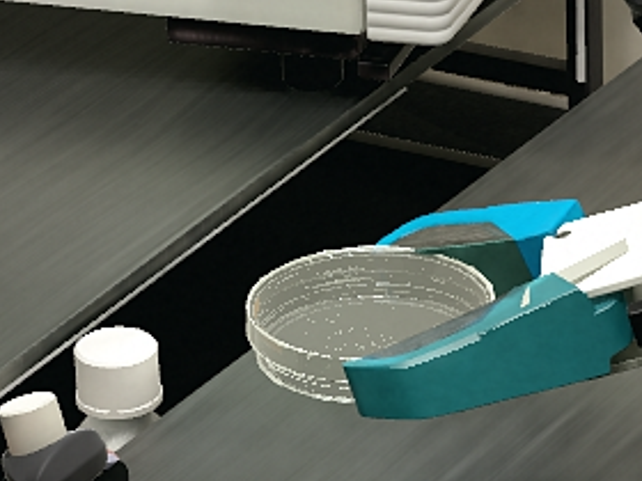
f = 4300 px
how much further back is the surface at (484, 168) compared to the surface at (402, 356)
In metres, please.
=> 0.7 metres
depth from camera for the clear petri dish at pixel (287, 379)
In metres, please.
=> 1.7 metres
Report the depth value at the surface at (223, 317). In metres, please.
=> 2.2 metres
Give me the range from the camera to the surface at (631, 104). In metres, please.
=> 2.1 metres
